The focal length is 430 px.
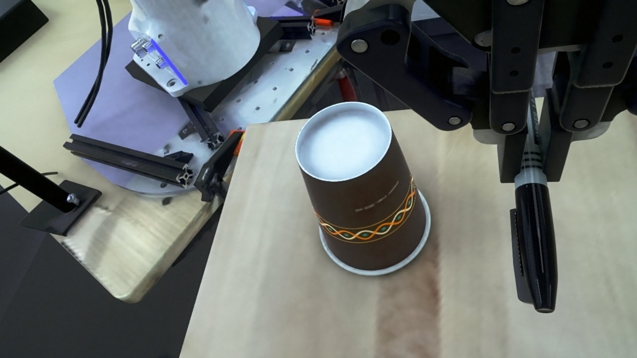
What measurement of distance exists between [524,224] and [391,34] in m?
0.093

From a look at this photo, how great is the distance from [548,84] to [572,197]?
4.273ft

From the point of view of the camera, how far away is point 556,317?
0.269 m

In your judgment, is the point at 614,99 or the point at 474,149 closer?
the point at 614,99

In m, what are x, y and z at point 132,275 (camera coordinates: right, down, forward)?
(-0.225, 0.117, 0.518)

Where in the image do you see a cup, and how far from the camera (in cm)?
(343, 149), 26.4 cm

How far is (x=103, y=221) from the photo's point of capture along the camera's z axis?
582 millimetres

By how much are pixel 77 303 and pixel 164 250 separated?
1.231 m

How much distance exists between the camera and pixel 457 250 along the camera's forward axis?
311 mm

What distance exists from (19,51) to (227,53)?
2.153 ft

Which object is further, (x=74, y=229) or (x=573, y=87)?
(x=74, y=229)

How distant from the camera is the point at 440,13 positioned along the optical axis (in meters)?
0.123

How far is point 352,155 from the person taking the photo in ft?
0.852

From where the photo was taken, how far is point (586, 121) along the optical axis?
0.145 meters

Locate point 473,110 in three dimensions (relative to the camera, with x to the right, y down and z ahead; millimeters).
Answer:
(57, -25, 157)

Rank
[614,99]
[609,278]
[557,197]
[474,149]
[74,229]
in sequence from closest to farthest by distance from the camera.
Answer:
1. [614,99]
2. [609,278]
3. [557,197]
4. [474,149]
5. [74,229]

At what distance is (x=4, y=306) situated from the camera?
159.6 centimetres

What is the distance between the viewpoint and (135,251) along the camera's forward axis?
1.761 ft
